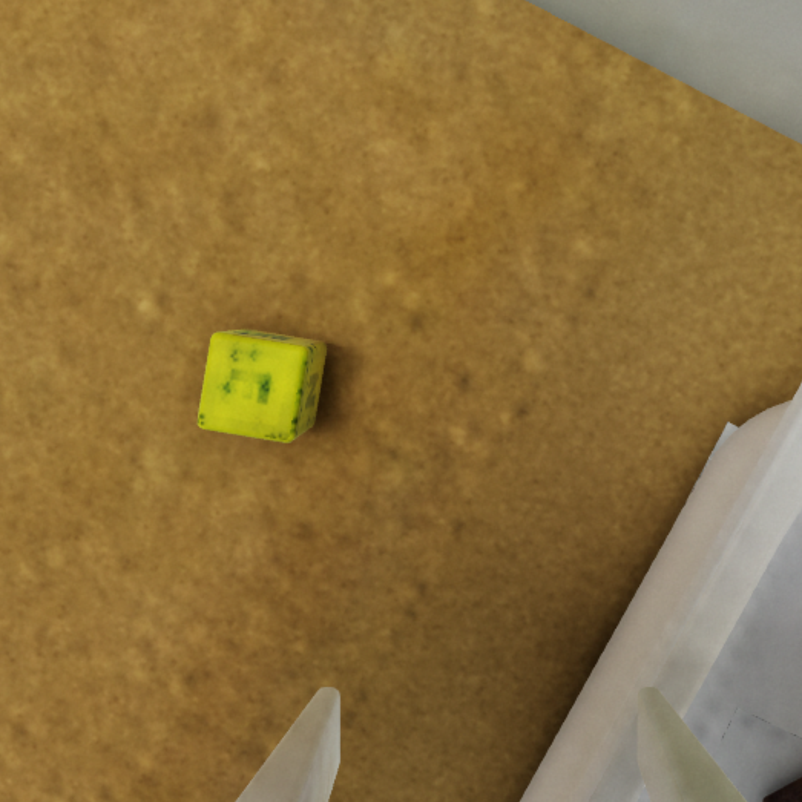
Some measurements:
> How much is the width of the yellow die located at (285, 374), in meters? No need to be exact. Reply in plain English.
A gripper closing on the yellow die located at (285, 374) needs an opening of about 0.05 m.
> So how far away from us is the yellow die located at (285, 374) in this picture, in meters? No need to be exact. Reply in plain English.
From the viewpoint of this photo, the yellow die located at (285, 374) is 0.26 m away.
